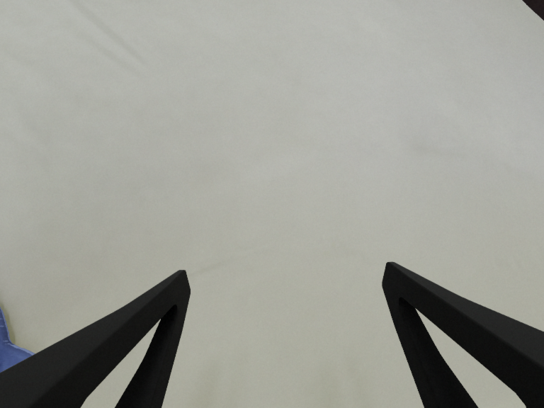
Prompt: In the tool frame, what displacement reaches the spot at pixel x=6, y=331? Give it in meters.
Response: left: 0.225 m, down: 0.105 m, forward: 0.045 m

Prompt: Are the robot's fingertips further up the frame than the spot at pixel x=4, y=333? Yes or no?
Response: yes

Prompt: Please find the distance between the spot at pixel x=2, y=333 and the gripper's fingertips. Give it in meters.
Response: 0.252 m

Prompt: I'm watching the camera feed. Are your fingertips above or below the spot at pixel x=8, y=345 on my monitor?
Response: above

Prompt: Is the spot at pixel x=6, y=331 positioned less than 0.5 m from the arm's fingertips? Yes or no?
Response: yes

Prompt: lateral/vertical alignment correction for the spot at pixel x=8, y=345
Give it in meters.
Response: left: 0.217 m, down: 0.109 m

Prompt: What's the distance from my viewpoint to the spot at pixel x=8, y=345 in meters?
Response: 0.196 m

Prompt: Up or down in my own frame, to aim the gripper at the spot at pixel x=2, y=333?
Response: down

